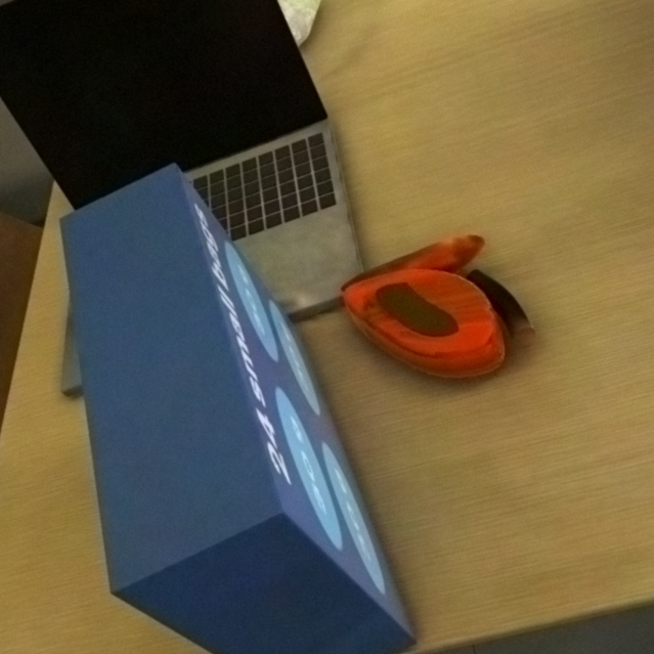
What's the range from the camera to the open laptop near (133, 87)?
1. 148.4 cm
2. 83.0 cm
2. 83.0 cm
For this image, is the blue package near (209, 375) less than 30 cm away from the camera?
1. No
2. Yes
1. No
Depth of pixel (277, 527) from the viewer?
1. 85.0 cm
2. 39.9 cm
2. 39.9 cm
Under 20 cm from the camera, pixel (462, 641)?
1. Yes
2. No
2. No
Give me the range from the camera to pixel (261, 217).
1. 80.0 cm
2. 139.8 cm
1. 80.0 cm
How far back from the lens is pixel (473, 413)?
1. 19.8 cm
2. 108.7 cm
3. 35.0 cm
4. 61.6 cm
4. 61.6 cm
